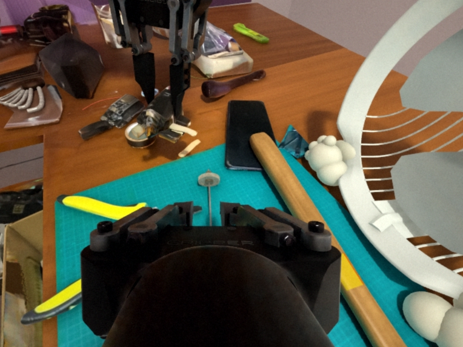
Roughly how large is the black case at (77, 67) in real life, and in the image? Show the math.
Actual size ~ 12.4 cm
Opposite edges: (47, 46), (97, 82)
Size in pixels = sqrt((97 - 47)**2 + (82 - 46)**2) = 62 px
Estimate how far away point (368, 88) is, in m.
0.26
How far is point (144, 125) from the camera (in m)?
0.24
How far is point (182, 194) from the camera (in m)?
0.28
